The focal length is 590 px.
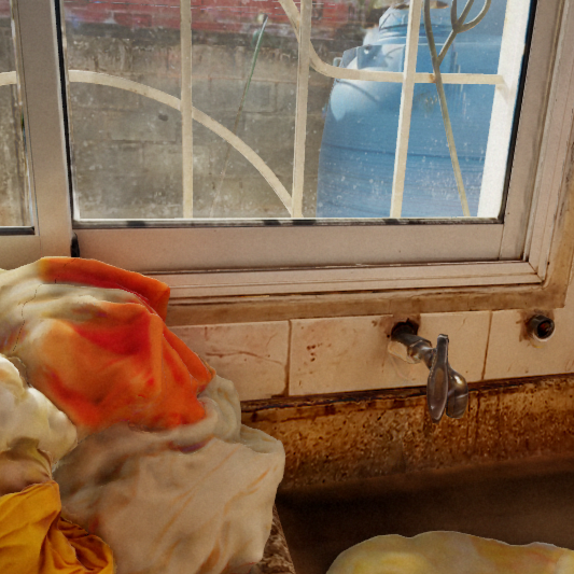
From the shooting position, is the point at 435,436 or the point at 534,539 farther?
the point at 435,436

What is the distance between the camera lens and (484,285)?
29.18 inches

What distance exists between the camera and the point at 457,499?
2.293 ft

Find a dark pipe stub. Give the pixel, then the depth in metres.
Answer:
(534, 329), 0.738 metres

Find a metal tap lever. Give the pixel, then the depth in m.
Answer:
(435, 392), 0.601 m

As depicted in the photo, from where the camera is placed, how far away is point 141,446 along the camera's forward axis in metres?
0.505

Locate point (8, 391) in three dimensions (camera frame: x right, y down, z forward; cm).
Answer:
(-20.5, 7.7, 43.7)

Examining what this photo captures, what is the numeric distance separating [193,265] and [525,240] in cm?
42.3

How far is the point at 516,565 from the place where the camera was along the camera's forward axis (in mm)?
582

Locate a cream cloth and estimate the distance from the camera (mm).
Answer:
(196, 500), 491 mm

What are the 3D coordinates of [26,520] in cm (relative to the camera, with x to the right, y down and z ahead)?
(-16.6, 14.9, 38.1)

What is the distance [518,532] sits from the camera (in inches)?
25.43

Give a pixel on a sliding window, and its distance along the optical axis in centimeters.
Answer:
[548,149], 70.4 centimeters

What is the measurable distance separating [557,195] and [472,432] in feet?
1.053

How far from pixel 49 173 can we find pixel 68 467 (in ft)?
0.923

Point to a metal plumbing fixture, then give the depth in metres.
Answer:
(414, 349), 0.668 metres

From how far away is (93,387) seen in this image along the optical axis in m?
0.492

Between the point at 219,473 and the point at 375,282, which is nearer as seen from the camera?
the point at 219,473

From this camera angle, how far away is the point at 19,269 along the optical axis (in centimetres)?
54.0

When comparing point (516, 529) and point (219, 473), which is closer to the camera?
point (219, 473)

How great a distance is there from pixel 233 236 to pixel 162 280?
0.096 metres

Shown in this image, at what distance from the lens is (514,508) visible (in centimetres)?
68.4
